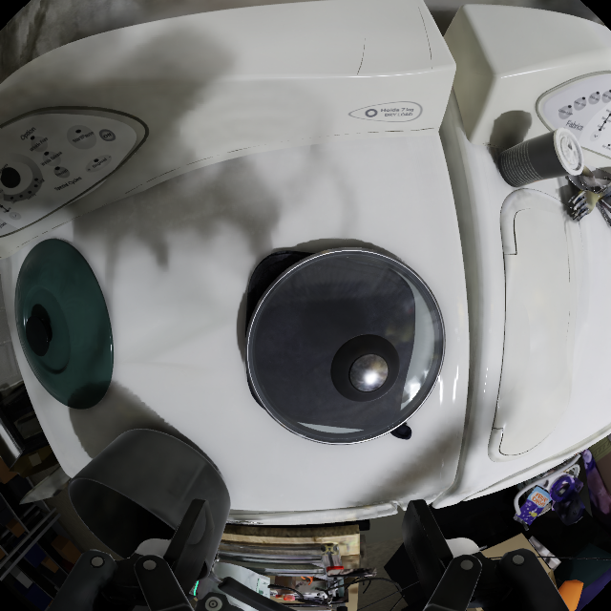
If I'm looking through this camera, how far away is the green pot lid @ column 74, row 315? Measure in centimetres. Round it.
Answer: 26 cm from the camera.
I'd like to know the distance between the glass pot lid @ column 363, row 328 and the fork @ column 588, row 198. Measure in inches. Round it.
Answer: 13 in
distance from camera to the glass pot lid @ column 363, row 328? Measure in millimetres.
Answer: Its depth is about 223 mm.
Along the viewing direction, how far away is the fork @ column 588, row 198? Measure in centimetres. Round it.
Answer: About 19 cm from the camera.
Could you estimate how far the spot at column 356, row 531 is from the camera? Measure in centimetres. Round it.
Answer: It's roughly 47 cm from the lens.
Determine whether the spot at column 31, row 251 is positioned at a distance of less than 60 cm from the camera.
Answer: yes
